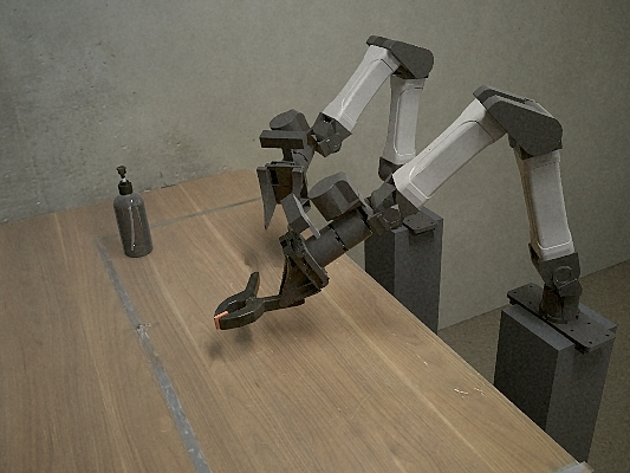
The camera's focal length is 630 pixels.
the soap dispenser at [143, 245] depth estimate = 1.42m.
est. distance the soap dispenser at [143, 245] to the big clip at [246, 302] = 0.43m.
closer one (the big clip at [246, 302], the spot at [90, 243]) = The big clip at [246, 302].
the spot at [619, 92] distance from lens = 2.47m.
